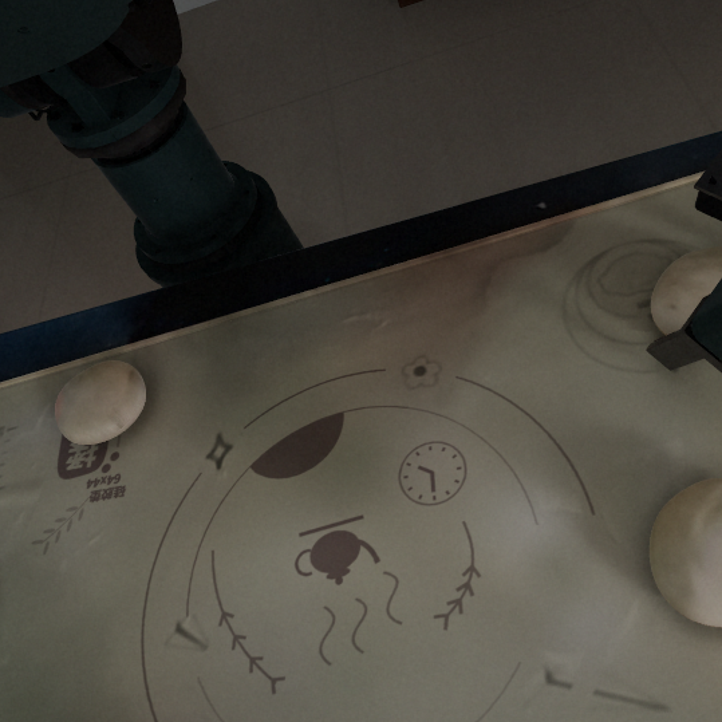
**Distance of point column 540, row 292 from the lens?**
I'd say 0.489 metres.

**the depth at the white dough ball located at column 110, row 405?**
I'd estimate 0.518 metres.

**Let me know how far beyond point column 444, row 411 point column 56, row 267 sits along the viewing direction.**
Point column 56, row 267 is farther by 1.548 metres.

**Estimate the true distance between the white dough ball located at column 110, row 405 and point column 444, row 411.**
Straight line: 0.222 metres.

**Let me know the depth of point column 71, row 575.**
The depth is 0.488 metres.

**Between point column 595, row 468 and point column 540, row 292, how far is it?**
Just about 0.127 metres.

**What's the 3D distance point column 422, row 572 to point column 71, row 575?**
Roughly 0.225 metres in a straight line.

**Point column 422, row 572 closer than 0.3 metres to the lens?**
No

